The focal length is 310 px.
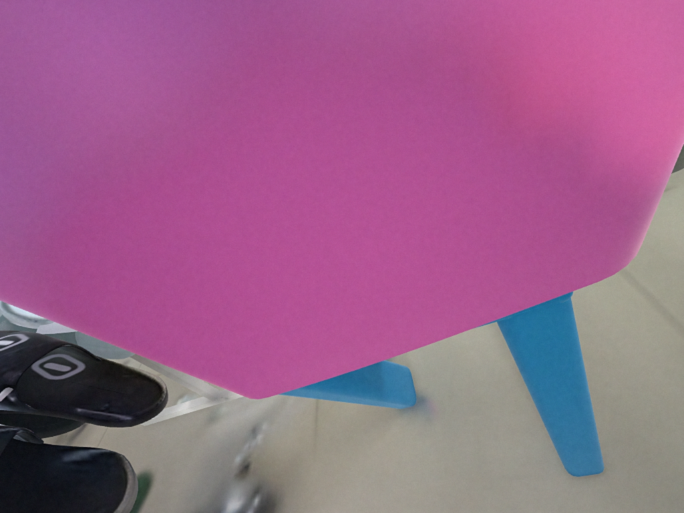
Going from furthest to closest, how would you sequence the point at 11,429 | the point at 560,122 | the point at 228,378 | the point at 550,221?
the point at 11,429 > the point at 228,378 > the point at 550,221 > the point at 560,122

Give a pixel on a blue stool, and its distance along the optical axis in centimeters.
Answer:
(552, 329), 21.9 centimeters

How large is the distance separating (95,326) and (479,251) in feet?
0.66

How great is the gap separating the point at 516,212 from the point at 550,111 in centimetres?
4.1

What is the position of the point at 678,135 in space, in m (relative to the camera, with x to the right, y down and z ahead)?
(0.128, -0.046, 0.117)

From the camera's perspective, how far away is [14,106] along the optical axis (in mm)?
89

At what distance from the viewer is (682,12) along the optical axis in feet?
0.28

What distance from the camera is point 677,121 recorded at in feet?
0.37

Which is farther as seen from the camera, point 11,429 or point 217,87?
point 11,429

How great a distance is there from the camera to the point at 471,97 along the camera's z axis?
97 mm

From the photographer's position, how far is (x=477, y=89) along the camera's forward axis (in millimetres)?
95

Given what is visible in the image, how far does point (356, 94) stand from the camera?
0.09 m

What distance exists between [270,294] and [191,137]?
0.264 feet

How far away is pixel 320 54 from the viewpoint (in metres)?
0.09

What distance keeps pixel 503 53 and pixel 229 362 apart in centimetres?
20.3

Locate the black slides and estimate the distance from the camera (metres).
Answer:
(69, 394), 0.383 metres

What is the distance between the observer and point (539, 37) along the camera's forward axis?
8.8 cm

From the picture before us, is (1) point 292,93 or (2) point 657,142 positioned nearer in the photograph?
(1) point 292,93

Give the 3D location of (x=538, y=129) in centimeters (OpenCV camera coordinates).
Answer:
(6.8, -4.4, 10.6)
